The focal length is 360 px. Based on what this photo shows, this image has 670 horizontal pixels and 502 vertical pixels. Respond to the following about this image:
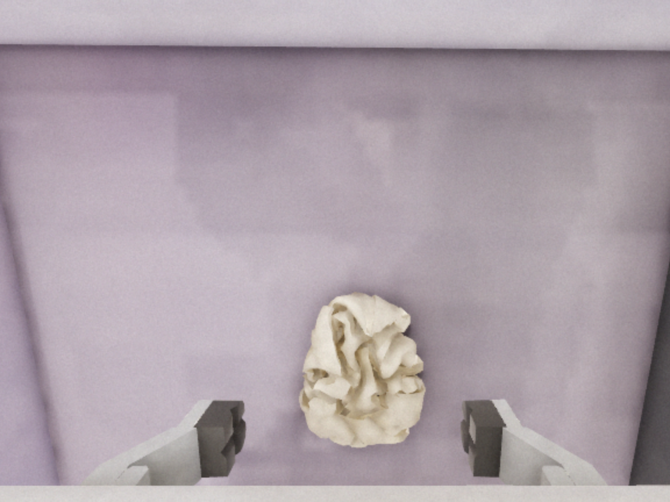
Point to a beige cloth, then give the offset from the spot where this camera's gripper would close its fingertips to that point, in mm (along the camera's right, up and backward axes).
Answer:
(334, 365), offset (-7, 3, -49)

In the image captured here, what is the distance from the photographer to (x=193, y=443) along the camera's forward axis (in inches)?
4.53

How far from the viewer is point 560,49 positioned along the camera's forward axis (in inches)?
6.48

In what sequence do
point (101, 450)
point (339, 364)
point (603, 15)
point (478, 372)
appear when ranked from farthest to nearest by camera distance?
point (101, 450) > point (478, 372) > point (339, 364) > point (603, 15)

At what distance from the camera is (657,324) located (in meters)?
0.19

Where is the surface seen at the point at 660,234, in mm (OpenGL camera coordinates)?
(177, 9, -176)

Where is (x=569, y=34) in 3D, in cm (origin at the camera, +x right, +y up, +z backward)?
(10.3, 9.5, -14.7)

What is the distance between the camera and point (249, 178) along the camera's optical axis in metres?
0.20

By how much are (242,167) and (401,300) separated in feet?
0.37

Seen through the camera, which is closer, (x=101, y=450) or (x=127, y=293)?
(x=127, y=293)

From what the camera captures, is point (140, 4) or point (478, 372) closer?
point (140, 4)

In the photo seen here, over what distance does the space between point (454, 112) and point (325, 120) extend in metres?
0.07

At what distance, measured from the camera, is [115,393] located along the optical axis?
231 mm

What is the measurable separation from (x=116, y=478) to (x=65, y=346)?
166 millimetres

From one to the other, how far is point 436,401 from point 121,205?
209 mm

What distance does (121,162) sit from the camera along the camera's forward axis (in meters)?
0.20

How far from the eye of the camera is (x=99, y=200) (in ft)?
0.68

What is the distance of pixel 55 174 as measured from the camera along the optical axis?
206 mm
